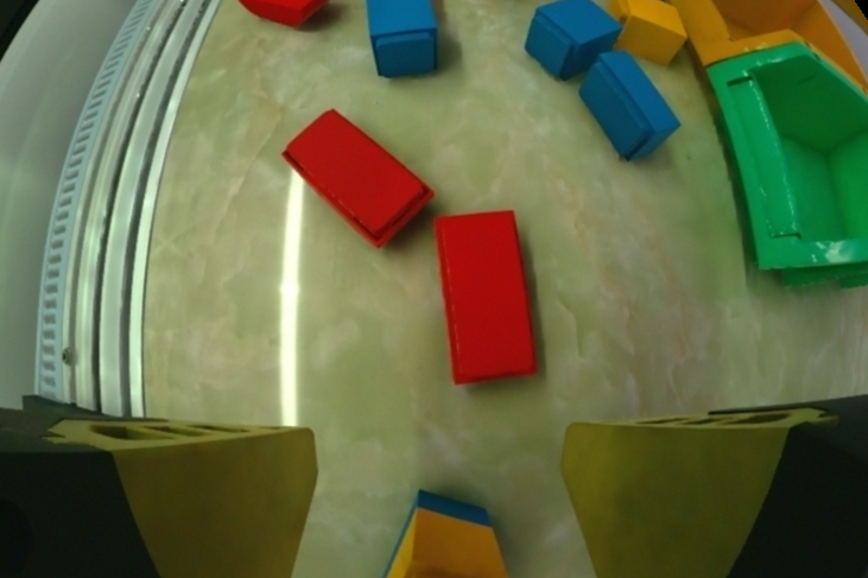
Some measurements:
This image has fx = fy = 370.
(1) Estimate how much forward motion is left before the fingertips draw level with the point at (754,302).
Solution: about 0.068 m
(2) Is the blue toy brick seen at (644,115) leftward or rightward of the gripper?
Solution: right
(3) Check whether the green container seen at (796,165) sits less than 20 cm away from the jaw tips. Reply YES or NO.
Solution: NO
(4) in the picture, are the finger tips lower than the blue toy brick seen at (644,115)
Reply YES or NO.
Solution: YES
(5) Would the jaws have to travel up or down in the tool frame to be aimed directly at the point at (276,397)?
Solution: down
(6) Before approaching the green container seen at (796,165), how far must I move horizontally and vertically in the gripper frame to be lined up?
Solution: 0.268 m right, 0.128 m up
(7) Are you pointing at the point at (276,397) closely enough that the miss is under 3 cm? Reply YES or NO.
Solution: NO
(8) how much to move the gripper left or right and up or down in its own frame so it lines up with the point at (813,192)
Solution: 0.287 m right, 0.111 m up
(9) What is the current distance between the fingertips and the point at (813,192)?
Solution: about 0.318 m
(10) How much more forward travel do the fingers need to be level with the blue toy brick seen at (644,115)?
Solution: about 0.059 m
